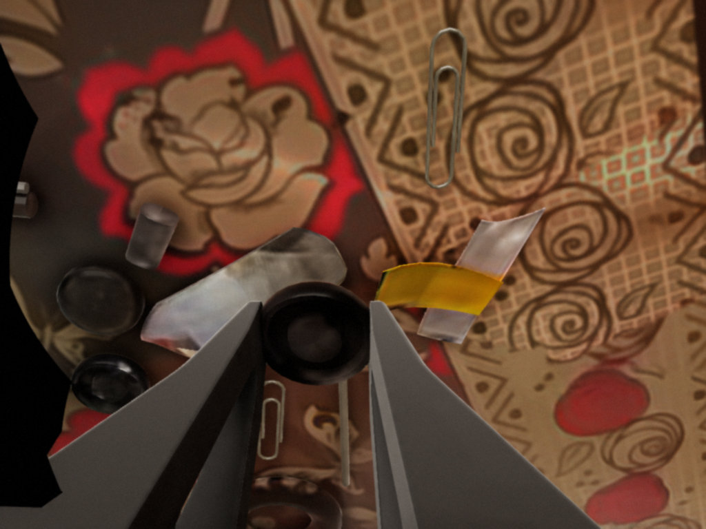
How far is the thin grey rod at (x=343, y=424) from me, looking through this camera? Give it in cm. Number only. 22.3
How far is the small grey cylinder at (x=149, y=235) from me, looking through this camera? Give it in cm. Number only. 16.7
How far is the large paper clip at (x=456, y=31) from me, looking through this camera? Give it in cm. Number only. 14.5
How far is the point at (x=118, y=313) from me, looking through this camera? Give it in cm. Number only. 18.4
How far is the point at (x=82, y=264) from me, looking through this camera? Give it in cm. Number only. 18.0
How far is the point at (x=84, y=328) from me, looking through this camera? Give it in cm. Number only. 18.8
